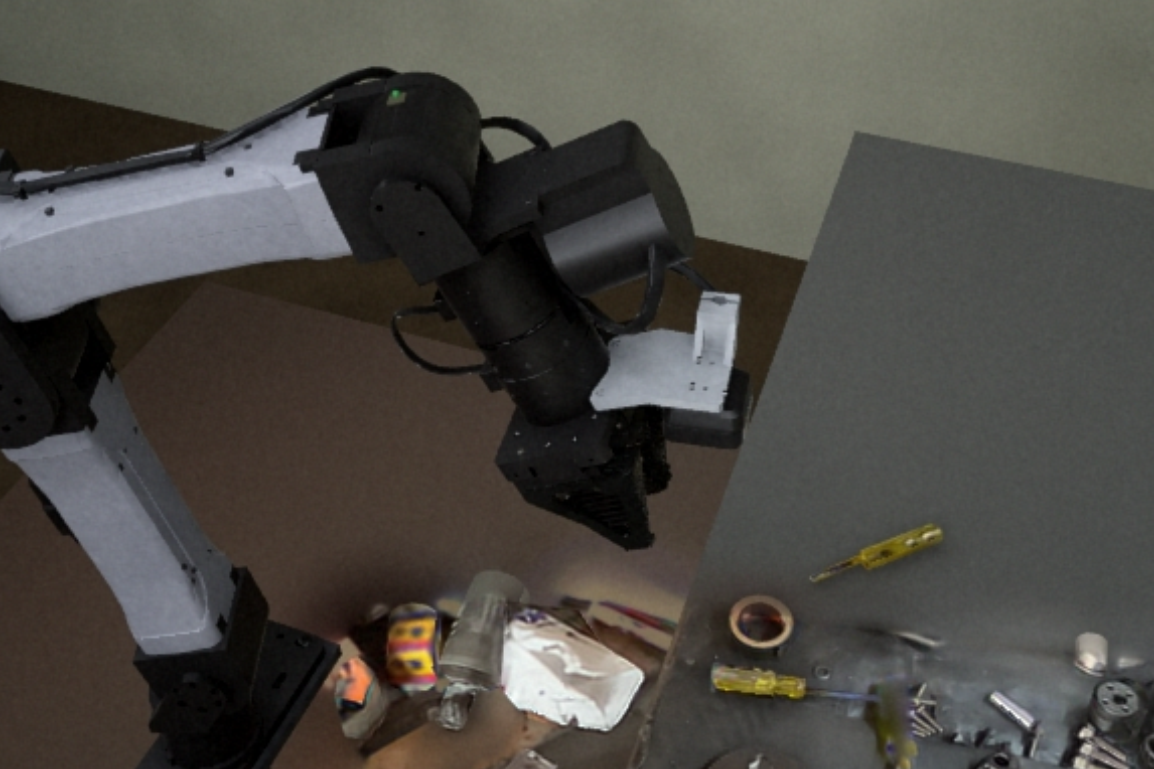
Question: How wide is the white bag?
A: 1.5 ft
B: 0.7 ft
Answer: B: 0.7 ft

Question: What's the camera's distance to the yellow screwdriver at [877, 552]?
A: 3.7 ft
B: 25.7 ft
C: 13.5 ft
D: 7.1 ft
Answer: A: 3.7 ft

Question: From where this photo was taken, how far away is the white bag?
A: 7.4 ft
B: 20.8 ft
C: 12.4 ft
D: 35.0 ft
Answer: A: 7.4 ft

